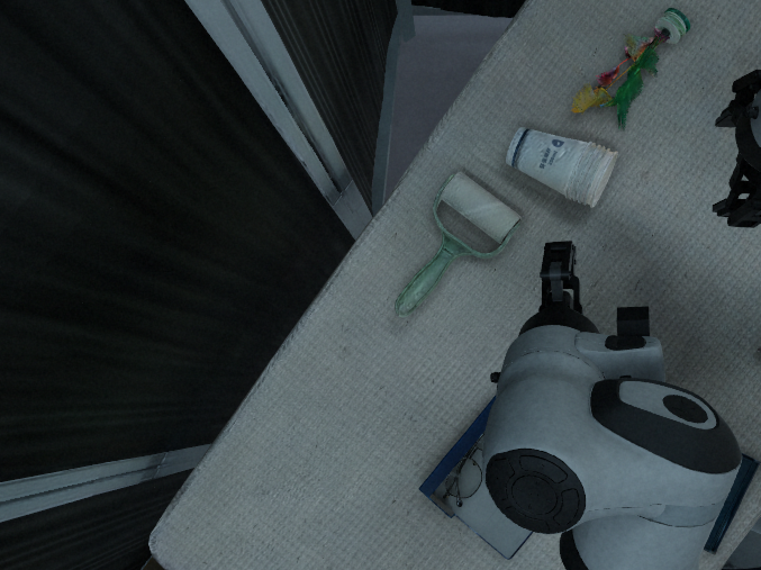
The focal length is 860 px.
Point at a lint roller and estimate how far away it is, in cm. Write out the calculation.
Location: (501, 222)
Opposite edges: (400, 316), (489, 193)
Size in pixels = sqrt((489 - 400)**2 + (316 - 193)**2) = 152 px
True size ~ 19.4 cm
Depth = focal length * true size / size in pixels = 860 * 19.4 / 152 = 109.8 cm
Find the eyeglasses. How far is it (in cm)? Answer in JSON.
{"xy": [464, 473], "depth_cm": 108.7}
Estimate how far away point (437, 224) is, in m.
1.134
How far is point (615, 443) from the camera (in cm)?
60.1
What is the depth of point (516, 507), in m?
0.608
